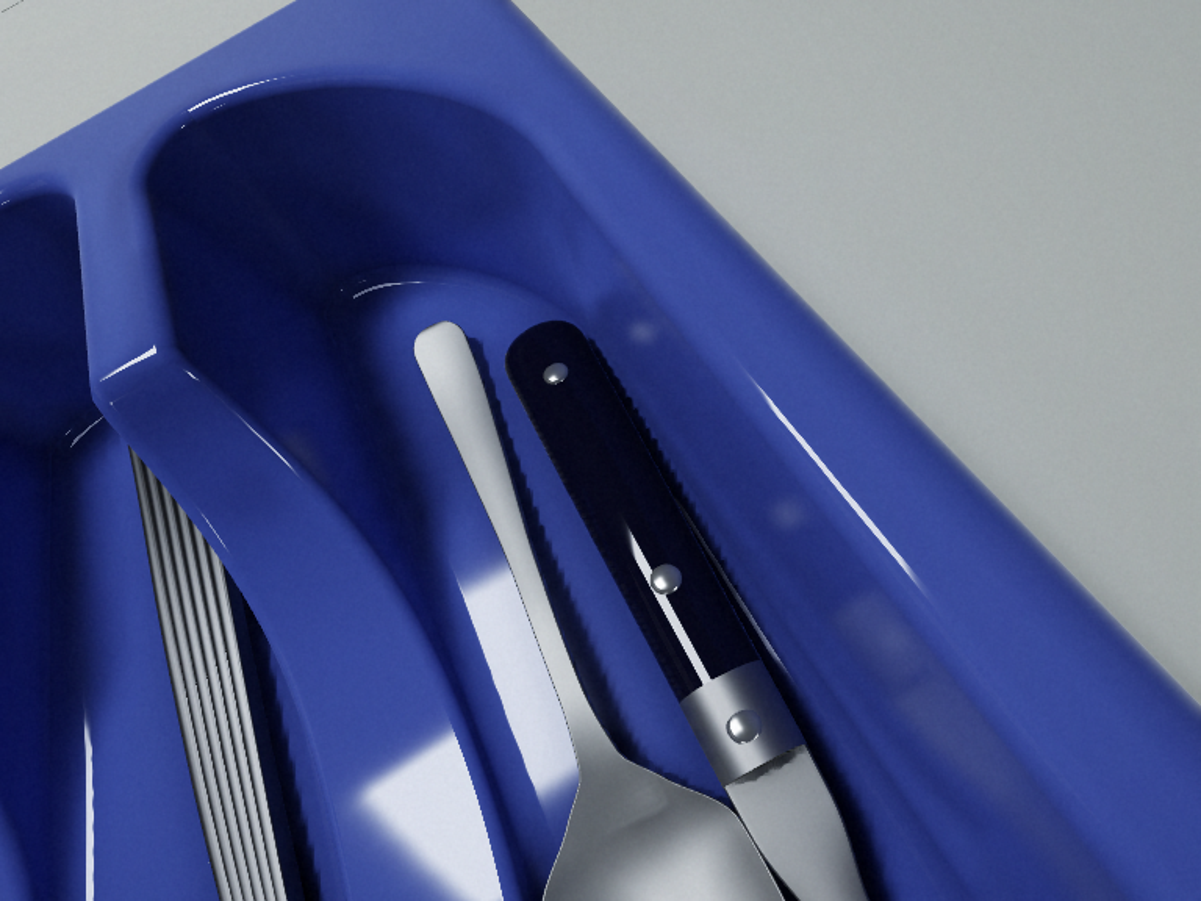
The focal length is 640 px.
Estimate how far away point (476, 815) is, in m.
0.083
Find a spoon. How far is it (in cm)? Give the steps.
Position in the image: (707, 643)
Opposite edges: (645, 642), (727, 599)
Size in pixels = √((727 − 645)² + (642 − 599)²) = 93 px
Physical size ≈ 1.2 cm
Depth = focal length × physical size ÷ size in pixels = 640 × 1.2 ÷ 93 = 8.3 cm
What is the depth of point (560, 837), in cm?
8.4
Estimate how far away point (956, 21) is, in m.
0.137
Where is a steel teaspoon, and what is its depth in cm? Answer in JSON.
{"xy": [616, 798], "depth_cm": 8.1}
